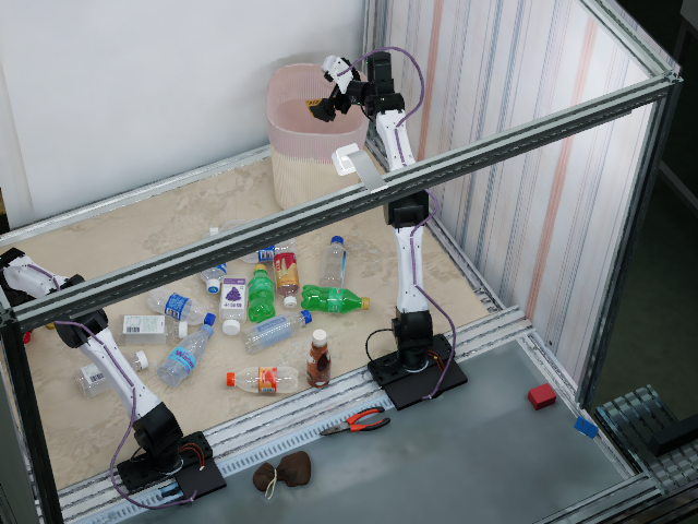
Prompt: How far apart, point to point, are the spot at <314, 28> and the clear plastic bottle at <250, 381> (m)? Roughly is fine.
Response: 0.9

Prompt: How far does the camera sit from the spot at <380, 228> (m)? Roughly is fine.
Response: 3.6

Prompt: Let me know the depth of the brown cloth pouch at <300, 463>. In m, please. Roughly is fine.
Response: 3.1

